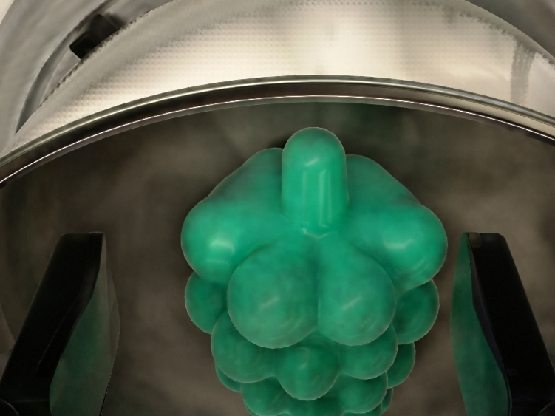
Operator: Tell me the distance from the viewpoint to the green toy located at (331, 304). Use cm.
Robot: Around 12.9 centimeters.
Operator: Tell me the distance from the viewpoint to point (103, 101). Use cm.
Robot: Around 10.1 centimeters.
Operator: Tell me the distance from the viewpoint to point (108, 188). Use cm.
Robot: Around 16.6 centimeters.
Operator: Tell me the distance from the viewpoint to point (417, 145). Use cm.
Robot: Around 15.8 centimeters.
Operator: Tell me the distance from the viewpoint to point (376, 261). Use cm.
Robot: Around 13.5 centimeters.
